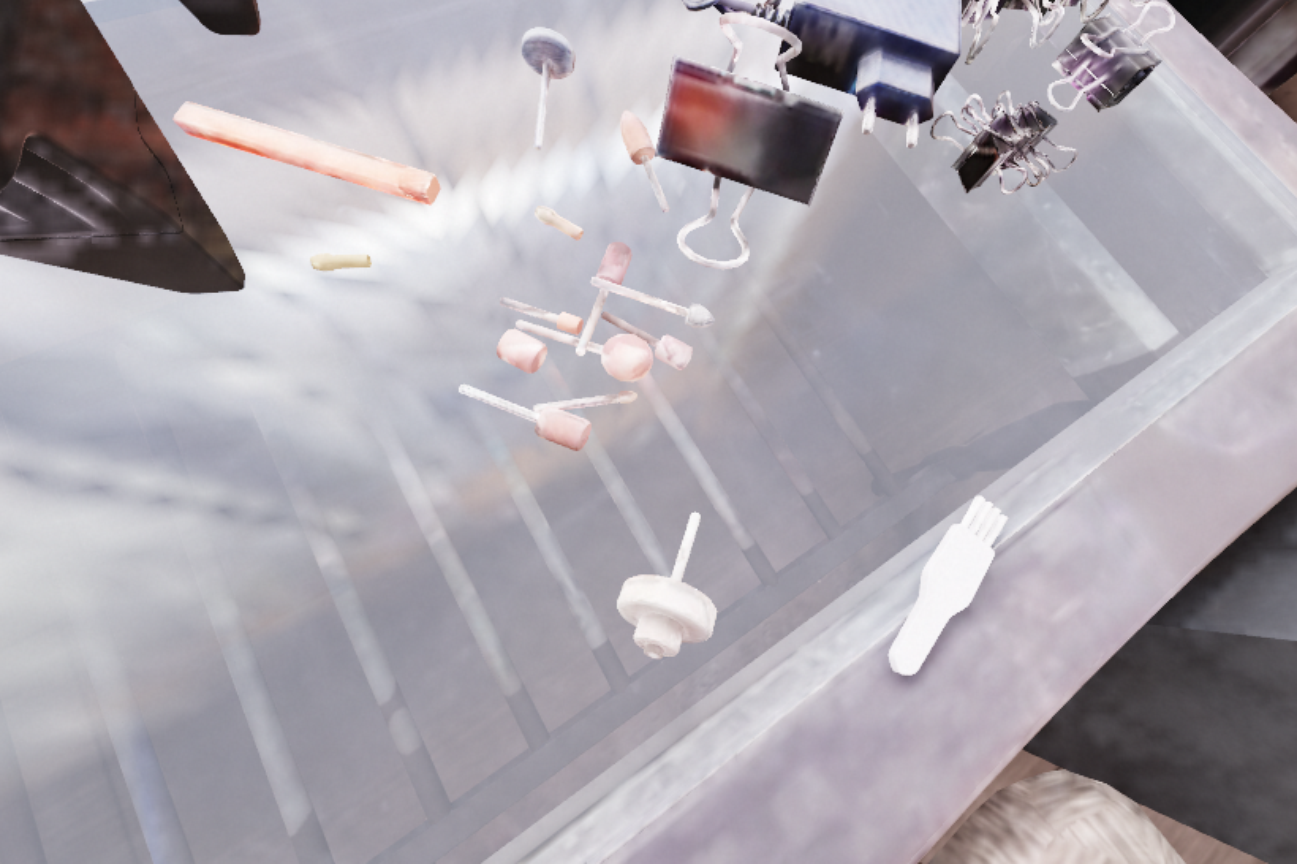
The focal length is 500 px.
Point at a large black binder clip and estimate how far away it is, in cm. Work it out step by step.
Pixel: (774, 133)
Endpoints: (662, 116), (820, 173)
Apparent size = √((820 − 662)² + (173 − 116)²) = 168 px
Actual size ≈ 6.1 cm
Depth = focal length × actual size ÷ apparent size = 500 × 6.1 ÷ 168 = 18.2 cm
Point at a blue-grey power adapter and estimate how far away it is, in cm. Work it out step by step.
Pixel: (859, 27)
Endpoints: (791, 8), (945, 76)
Apparent size = √((945 − 791)² + (76 − 8)²) = 168 px
Actual size ≈ 6.7 cm
Depth = focal length × actual size ÷ apparent size = 500 × 6.7 ÷ 168 = 19.9 cm
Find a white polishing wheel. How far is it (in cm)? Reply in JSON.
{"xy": [691, 616], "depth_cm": 12.0}
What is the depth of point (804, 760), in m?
0.136
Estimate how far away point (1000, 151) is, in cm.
19.4
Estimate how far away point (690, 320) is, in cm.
16.4
